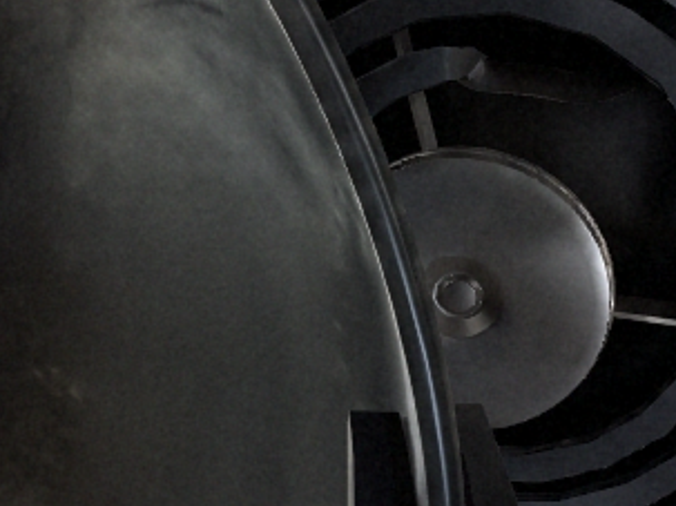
lens-to-point at x=152, y=317 distance (centimeters) ... 17
viewer distance to the point at x=340, y=310 (centimeters) ... 15
the point at x=623, y=148 depth (from camera) (centimeters) ... 22
real distance the point at x=340, y=310 to the point at x=623, y=148 (centimeters) ... 10
